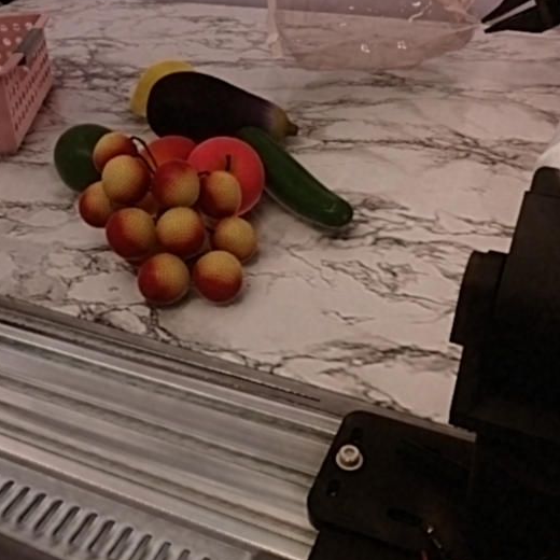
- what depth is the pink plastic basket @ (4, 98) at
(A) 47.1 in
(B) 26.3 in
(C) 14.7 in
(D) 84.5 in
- (B)
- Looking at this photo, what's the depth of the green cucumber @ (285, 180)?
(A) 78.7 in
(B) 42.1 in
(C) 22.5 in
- (C)
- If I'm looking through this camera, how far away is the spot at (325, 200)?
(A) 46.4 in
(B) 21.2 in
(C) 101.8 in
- (B)
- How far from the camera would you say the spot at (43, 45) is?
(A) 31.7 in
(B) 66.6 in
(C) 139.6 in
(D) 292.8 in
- (A)
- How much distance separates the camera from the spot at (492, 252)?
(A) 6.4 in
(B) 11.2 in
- (B)
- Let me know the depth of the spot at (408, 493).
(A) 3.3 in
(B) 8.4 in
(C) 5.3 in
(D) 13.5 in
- (D)
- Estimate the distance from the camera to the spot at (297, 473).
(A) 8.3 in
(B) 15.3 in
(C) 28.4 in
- (B)
